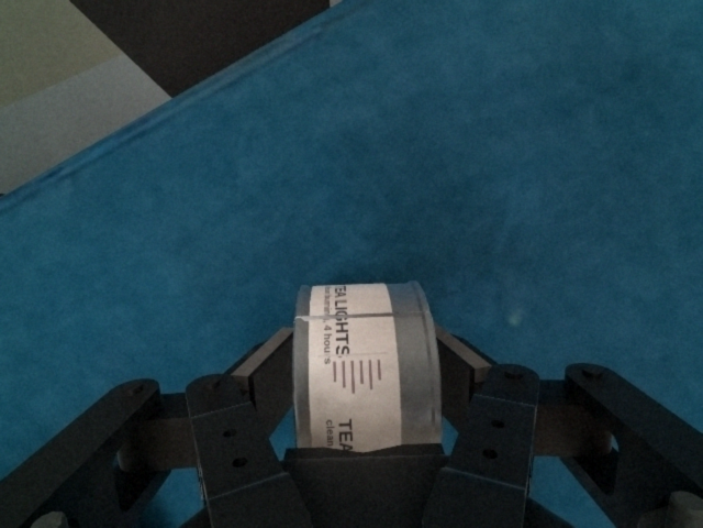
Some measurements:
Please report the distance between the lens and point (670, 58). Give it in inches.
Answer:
Its depth is about 7.2 in.
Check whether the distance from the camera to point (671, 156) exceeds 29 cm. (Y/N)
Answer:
N.
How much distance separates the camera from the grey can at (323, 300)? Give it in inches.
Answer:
Roughly 4.9 in.
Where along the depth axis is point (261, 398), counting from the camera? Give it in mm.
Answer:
Somewhere near 119 mm.
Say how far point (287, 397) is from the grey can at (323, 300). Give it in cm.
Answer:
They're about 3.6 cm apart.
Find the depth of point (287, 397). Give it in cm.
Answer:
Approximately 13.6 cm.
